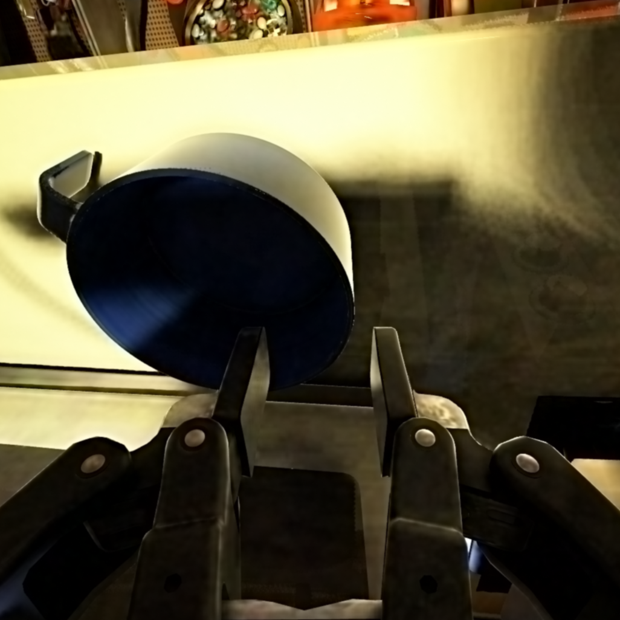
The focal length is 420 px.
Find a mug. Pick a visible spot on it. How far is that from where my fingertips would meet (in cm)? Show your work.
Where the fingertips would meet: at (317, 350), depth ~ 13.2 cm
Mug: at (195, 282), depth ~ 21.5 cm
Ahead = object depth - fingertip depth = 21.5 - 13.2 = 8.3 cm
Right of the fingertips ~ -6.5 cm
Down from the fingertips ~ -2.3 cm
Distance = sqrt(ahead**2 + right**2 + down**2) = sqrt(8.3**2 + (-6.5)**2 + (-2.3)**2) = 10.8 cm
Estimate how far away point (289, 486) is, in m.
0.20
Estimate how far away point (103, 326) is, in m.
0.17
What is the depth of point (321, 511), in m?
0.18
